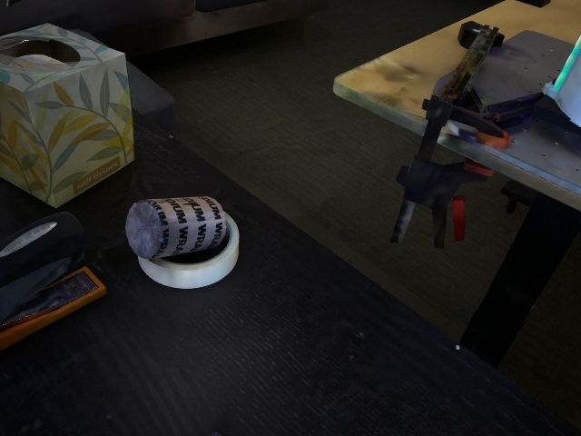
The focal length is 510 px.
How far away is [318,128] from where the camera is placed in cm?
212.7

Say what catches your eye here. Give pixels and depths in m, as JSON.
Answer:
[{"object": "tape roll", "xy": [216, 270], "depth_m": 0.452}, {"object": "bandage roll", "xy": [177, 220], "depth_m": 0.430}]

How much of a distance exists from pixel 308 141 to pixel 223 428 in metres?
1.747

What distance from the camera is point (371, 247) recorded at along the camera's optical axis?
63.01 inches

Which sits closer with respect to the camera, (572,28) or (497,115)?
(497,115)

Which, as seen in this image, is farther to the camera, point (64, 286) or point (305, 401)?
point (64, 286)

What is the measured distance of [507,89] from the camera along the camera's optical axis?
75.5cm

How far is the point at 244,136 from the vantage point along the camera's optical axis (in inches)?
79.62

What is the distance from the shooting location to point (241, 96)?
2.274 meters

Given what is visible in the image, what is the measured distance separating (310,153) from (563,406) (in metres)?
1.175

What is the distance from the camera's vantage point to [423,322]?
17.76 inches

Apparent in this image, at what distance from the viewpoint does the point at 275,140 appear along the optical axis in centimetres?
202.4

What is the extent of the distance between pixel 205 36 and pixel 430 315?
1.541m

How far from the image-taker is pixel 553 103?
2.141 ft

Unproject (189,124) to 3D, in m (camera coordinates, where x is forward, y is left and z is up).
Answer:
(2.049, 0.406, 0.373)

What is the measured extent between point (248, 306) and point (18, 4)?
1.667 meters

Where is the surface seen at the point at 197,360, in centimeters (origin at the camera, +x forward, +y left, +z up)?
(40.0, 7.3, -11.1)

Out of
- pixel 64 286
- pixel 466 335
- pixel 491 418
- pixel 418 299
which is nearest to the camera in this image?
pixel 491 418
